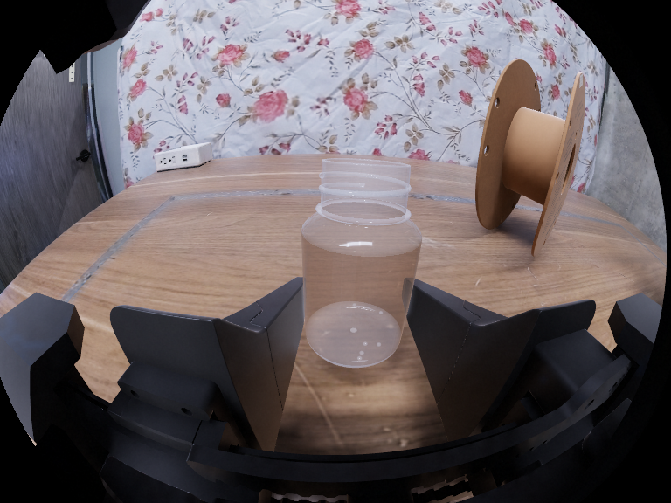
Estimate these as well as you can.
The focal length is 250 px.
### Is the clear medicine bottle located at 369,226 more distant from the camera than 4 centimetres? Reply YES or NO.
YES.

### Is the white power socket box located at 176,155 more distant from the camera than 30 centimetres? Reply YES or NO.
YES.

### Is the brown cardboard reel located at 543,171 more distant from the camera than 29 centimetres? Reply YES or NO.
NO.

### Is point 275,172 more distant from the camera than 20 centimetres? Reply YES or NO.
YES.

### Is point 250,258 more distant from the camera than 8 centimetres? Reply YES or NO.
YES.

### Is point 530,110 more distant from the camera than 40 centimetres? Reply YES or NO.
NO.

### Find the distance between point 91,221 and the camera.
26.4 centimetres.

